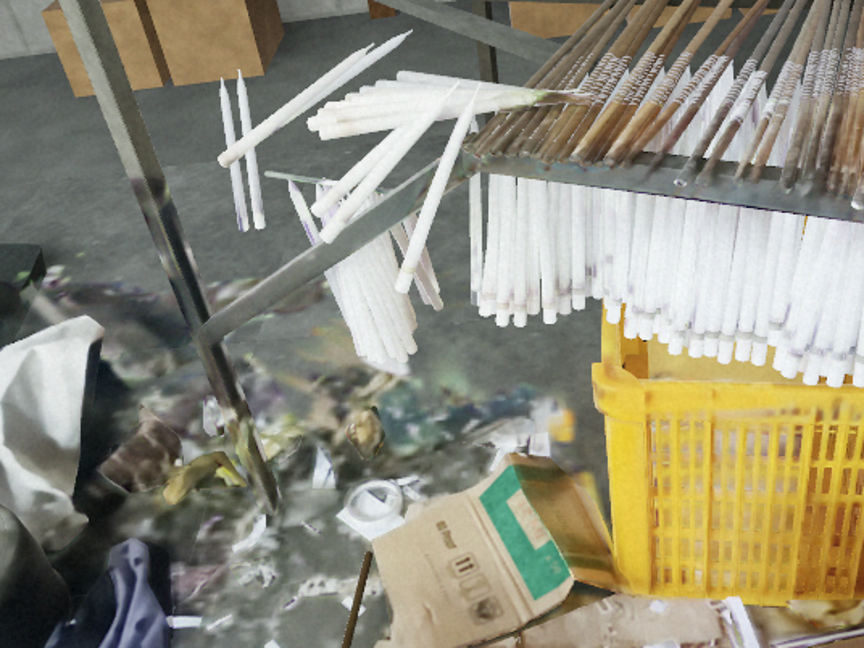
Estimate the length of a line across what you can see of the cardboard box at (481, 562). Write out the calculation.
Actual size ≈ 30.5 cm
Edges: (387, 604), (599, 512)
Size in the image = sqrt((599 - 387)^2 + (604 - 512)^2) = 231 px
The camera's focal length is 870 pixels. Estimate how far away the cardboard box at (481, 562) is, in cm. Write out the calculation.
Distance from the camera = focal length * actual size / size in the image = 870 * 30.5 / 231 = 114.9 cm
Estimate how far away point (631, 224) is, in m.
0.807
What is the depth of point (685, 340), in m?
0.787
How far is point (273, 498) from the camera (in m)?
1.275
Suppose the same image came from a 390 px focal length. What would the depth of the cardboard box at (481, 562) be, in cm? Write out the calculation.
Distance from the camera = focal length * actual size / size in the image = 390 * 30.5 / 231 = 51.5 cm
